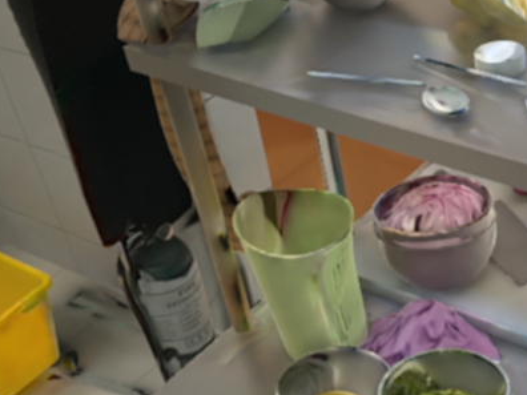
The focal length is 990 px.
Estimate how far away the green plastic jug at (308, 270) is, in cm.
133.3
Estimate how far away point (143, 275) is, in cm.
229.3
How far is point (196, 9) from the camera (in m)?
1.200
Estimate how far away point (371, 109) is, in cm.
98.9
